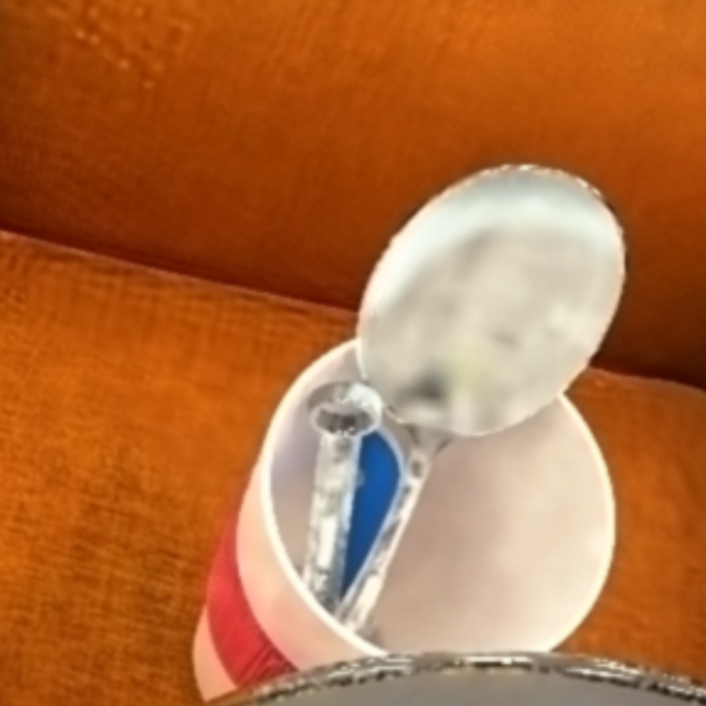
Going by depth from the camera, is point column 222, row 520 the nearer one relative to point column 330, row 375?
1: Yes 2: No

2

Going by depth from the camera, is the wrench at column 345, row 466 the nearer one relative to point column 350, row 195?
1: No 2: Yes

2

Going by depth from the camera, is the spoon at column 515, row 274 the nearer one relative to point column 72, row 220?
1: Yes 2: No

1

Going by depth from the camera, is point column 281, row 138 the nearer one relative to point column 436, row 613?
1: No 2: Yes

1

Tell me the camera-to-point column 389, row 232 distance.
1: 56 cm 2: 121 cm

1

